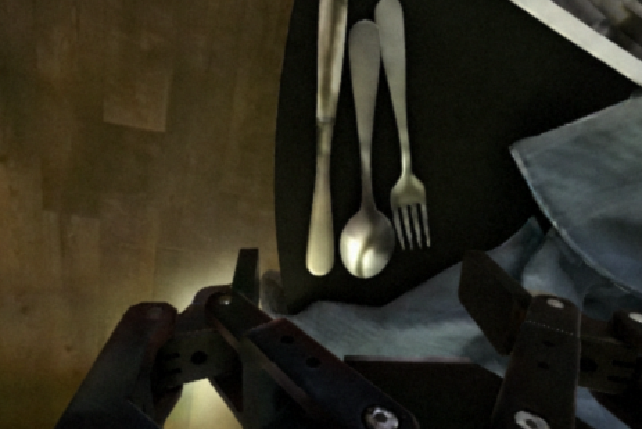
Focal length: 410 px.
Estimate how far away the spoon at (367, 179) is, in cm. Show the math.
Real size ≈ 17.1 cm
Edges: (367, 21), (367, 277)
Size in pixels = 277 - 21 = 256 px
Depth = focal length * real size / size in pixels = 410 * 17.1 / 256 = 27.4 cm
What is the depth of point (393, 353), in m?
0.292
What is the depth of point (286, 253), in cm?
30.4
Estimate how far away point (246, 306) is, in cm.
11.1
